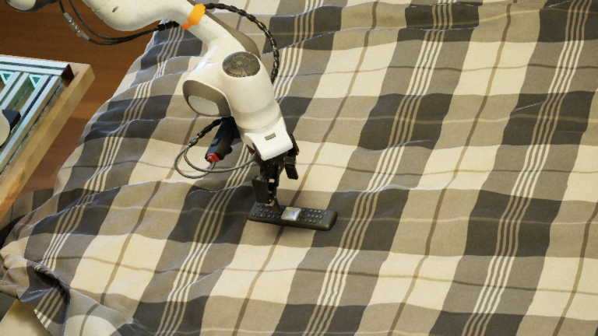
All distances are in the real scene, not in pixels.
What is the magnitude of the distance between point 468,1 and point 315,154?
20.19 inches

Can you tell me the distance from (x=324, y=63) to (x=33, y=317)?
33.84 inches

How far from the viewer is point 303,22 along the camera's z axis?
16.234 ft

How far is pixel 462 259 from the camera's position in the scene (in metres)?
4.316

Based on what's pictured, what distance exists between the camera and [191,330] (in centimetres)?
437.2

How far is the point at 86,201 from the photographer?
469.8 cm

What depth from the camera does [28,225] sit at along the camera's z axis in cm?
475.0

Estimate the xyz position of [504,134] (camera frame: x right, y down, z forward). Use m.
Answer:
(0.408, -0.067, 4.527)

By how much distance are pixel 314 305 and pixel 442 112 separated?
56.3cm

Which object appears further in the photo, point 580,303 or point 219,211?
point 219,211

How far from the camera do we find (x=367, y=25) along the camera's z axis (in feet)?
16.103

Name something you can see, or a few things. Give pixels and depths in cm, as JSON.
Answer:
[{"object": "remote control", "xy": [318, 218], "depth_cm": 447.0}]

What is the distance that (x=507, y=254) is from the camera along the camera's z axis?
430.2 centimetres

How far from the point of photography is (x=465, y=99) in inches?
183.09

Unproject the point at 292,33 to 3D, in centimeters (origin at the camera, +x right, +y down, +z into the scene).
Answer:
(-1.4, -29.4, 495.2)

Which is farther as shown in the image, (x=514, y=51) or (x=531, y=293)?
(x=514, y=51)

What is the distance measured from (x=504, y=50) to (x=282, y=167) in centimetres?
59.5

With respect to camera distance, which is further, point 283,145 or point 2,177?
point 2,177
